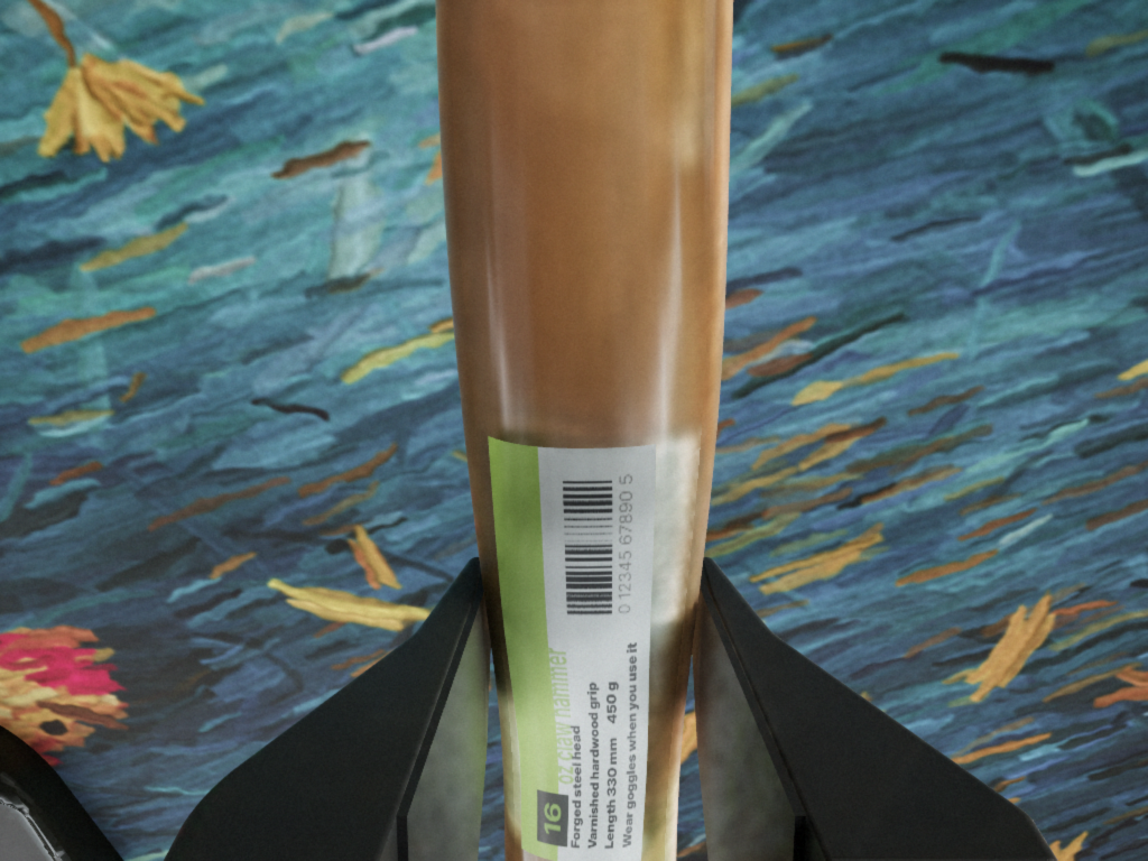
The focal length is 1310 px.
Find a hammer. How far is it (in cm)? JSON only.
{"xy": [588, 110], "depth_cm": 12.8}
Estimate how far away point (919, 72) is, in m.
0.216
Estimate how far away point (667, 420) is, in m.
0.151
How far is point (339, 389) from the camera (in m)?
0.254
